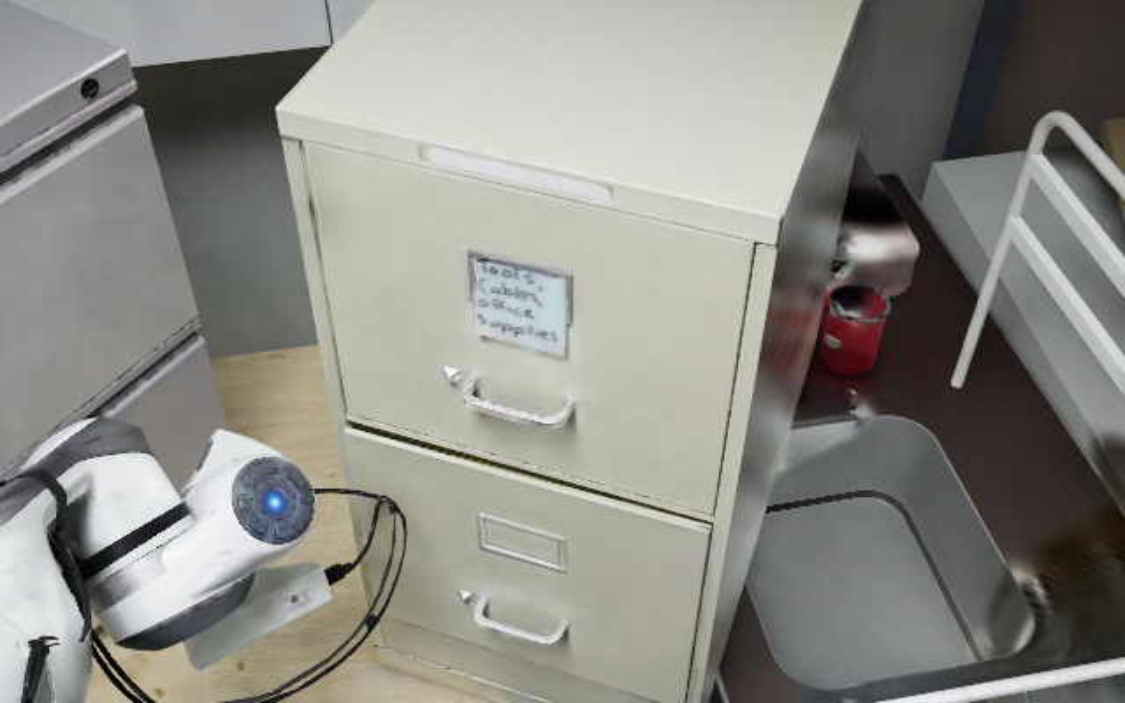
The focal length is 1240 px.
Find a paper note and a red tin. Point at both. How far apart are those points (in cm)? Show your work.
Paper note: pixel (533, 313), depth ≈ 96.0 cm
Red tin: pixel (853, 327), depth ≈ 174.0 cm
Offset across the image ≈ 43.2 cm
Depth offset = 174.0 - 96.0 = 78.0 cm
Total distance = √(offset across the image² + depth offset²) = √(43.2² + 78.0²) = 89.2 cm
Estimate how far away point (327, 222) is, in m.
0.976
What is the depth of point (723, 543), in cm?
108.1
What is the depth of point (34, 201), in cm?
111.6
